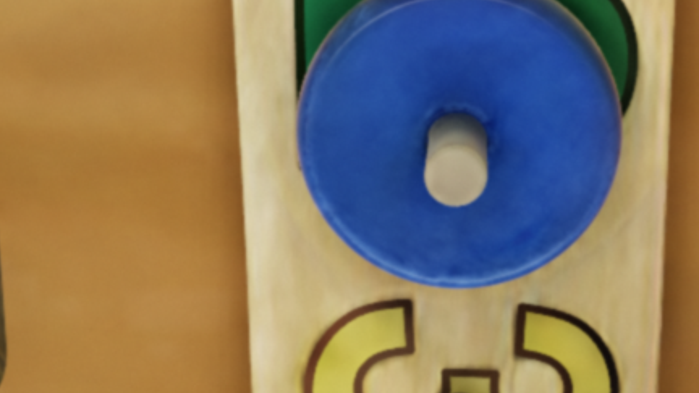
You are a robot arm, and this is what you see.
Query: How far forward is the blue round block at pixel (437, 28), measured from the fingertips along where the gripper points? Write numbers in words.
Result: thirty-three millimetres
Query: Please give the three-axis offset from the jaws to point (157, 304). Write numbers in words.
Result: left: forty millimetres, down: thirty-five millimetres, forward: fifty-seven millimetres
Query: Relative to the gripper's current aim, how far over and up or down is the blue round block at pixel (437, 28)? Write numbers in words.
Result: left: zero millimetres, up: ten millimetres
